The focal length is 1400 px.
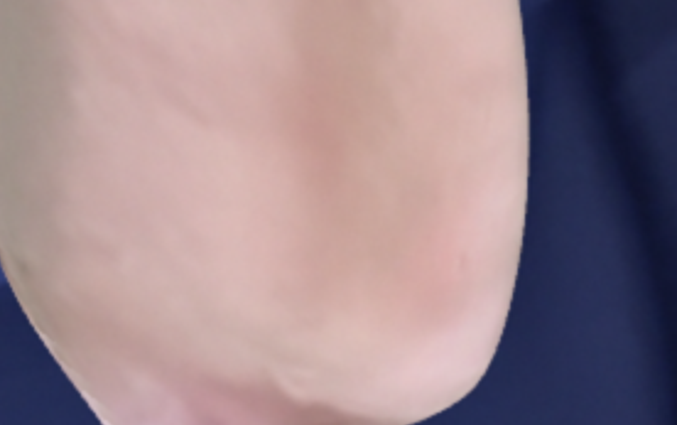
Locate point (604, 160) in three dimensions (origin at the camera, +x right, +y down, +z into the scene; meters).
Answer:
(0.029, -0.006, 0.154)

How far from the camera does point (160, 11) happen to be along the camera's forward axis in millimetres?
136

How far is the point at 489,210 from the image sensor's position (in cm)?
13.3

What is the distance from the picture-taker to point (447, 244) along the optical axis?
127 mm

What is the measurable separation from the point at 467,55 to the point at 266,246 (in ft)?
0.093

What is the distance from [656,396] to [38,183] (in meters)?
0.067

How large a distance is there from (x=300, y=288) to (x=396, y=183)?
0.013 m

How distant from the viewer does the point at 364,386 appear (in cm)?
12.8

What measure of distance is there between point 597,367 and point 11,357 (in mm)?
66

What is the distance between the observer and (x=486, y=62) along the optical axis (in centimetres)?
13.7

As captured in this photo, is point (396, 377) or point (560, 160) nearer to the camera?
point (396, 377)

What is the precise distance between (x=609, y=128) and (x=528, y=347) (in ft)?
0.088

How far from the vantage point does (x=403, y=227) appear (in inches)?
4.86

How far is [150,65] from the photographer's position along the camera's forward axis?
13.4cm

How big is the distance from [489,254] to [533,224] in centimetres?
2.1

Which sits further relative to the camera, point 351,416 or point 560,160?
point 560,160

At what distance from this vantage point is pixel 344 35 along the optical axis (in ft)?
0.423

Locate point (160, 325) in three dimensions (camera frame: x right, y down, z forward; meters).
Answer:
(-0.017, 0.010, 0.131)

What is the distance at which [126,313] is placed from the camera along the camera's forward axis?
5.22 inches

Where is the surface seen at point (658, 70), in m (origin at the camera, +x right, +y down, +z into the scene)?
(0.036, -0.016, 0.158)
